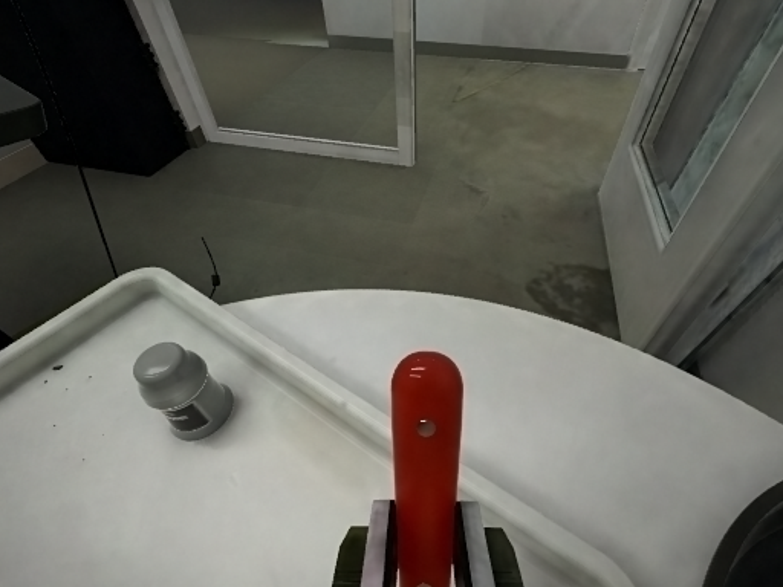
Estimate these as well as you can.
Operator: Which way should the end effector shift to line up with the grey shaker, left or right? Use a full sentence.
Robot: The side of the gripper that the grey shaker is on is the left.
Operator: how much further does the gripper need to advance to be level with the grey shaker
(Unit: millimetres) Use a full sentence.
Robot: The grey shaker lies ahead of the gripper tips, along the gripper axis, by 118 millimeters.
